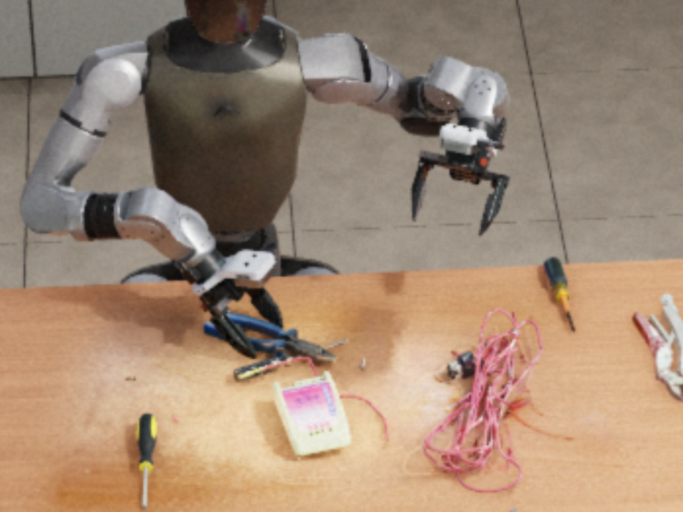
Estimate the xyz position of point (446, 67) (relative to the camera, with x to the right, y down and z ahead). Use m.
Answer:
(0.134, -0.240, 4.253)

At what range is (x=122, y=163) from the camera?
19.364 ft

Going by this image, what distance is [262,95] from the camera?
166.19 inches

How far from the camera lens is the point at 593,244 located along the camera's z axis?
5.696 m

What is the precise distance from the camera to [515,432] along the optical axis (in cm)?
413.1

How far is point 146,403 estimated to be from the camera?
418.4cm

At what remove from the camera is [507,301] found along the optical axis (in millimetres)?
4347

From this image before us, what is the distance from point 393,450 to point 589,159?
1877 millimetres

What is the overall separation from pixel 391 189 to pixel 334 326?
1.542 meters

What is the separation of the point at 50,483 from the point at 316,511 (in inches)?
13.02

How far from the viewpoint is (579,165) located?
5884mm

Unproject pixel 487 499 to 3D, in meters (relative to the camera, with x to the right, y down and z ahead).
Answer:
(0.177, 0.295, 4.029)

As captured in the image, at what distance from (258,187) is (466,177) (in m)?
0.281

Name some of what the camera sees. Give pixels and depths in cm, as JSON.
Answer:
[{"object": "blue handled pliers", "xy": [265, 346], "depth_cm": 424.8}]

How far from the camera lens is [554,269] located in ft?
14.300
